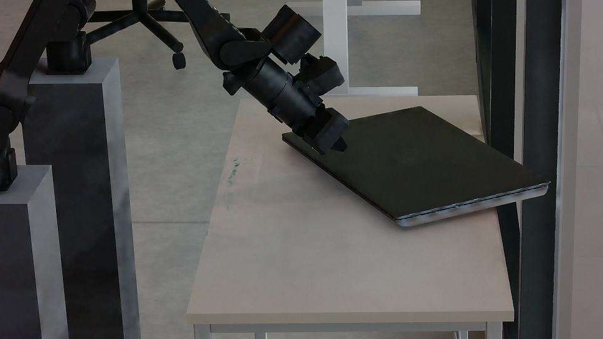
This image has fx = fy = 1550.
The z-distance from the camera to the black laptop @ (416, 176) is 2.2 meters.
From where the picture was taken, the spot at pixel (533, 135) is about 2.4 meters away.
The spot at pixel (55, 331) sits 2.2 meters from the camera.
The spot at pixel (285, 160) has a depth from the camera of 2.4 meters.
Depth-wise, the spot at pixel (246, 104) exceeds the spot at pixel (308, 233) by 0.5 meters.
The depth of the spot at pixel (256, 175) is 2.3 meters.
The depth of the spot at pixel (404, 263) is 2.0 meters.
